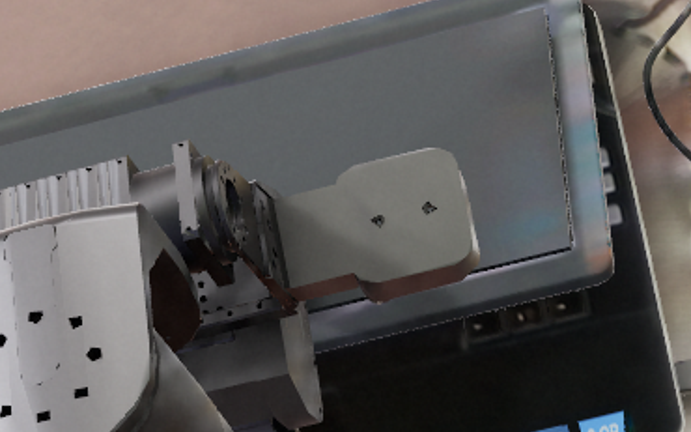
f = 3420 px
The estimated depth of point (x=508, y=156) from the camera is 1.52 m.
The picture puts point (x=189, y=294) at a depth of 1.24 m.
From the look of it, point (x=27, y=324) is 1.17 m from the camera.
